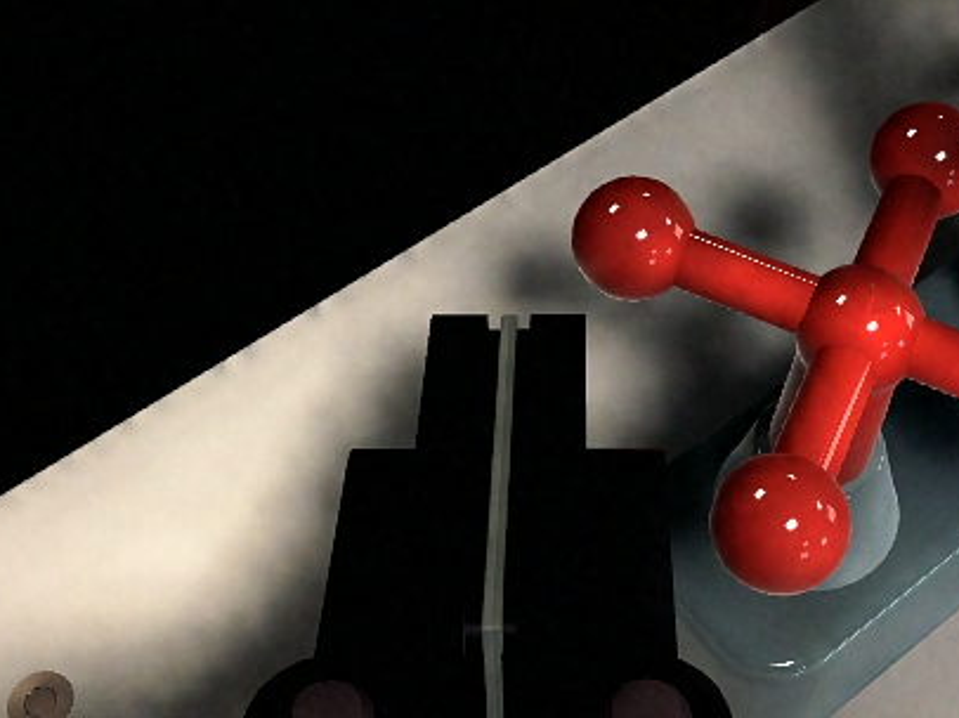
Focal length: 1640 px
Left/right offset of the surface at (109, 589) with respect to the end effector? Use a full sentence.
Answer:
The off-center distance of the surface at (109, 589) from the gripper centerline is 5.3 cm to the left.
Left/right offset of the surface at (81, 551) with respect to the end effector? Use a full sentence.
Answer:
The off-center distance of the surface at (81, 551) from the gripper centerline is 5.8 cm to the left.
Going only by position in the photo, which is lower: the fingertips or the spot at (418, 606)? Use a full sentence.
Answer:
In the photo, the spot at (418, 606) appears lower than the fingertips.
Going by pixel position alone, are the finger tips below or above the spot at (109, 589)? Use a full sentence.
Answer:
In the image, the finger tips are above the spot at (109, 589).
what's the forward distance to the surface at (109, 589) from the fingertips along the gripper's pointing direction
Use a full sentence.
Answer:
Ignoring sideways offset, the surface at (109, 589) is ahead of the fingertips along the gripper's axis by 2.5 cm.
